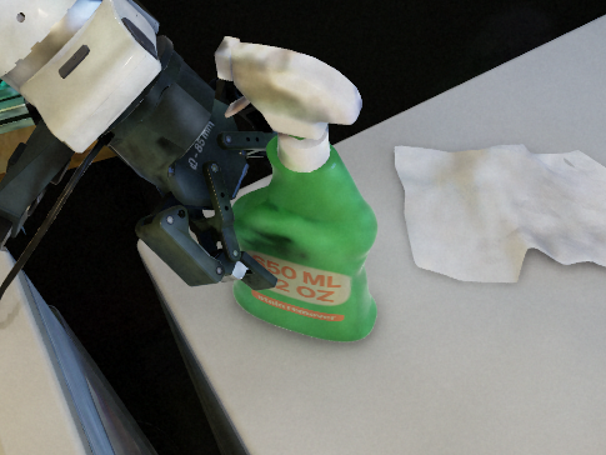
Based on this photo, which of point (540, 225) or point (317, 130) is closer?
point (317, 130)

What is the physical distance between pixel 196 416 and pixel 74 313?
410mm

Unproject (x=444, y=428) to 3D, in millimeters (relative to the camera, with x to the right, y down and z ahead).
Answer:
(106, 151, 516)

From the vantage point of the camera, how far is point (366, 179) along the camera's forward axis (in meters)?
0.65

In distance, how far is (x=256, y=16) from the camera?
223.9cm

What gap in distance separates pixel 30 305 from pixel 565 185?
1.549 ft

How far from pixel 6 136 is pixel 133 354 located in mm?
782

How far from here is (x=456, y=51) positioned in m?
2.11

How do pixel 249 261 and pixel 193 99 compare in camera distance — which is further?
pixel 249 261

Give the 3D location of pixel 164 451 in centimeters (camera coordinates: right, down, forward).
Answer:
(-29.4, 47.5, 143.3)

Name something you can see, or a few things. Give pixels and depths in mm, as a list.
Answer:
- white cloth (470, 233): 609 mm

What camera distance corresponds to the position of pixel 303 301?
1.714 feet

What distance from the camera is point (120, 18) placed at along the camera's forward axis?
35.7 centimetres

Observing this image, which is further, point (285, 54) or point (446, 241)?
point (446, 241)

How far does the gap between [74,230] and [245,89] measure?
1.51 meters

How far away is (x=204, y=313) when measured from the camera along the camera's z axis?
0.57m

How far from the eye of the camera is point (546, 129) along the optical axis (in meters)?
0.69

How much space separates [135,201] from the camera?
1.68 metres
